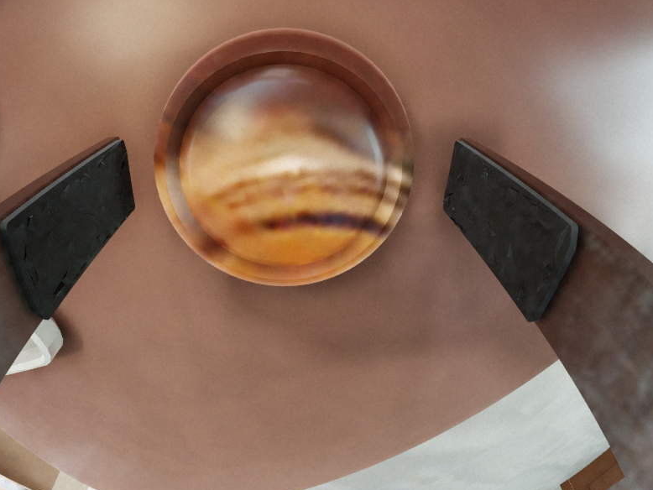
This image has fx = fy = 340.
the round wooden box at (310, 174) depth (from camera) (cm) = 7.2
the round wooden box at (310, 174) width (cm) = 6.0
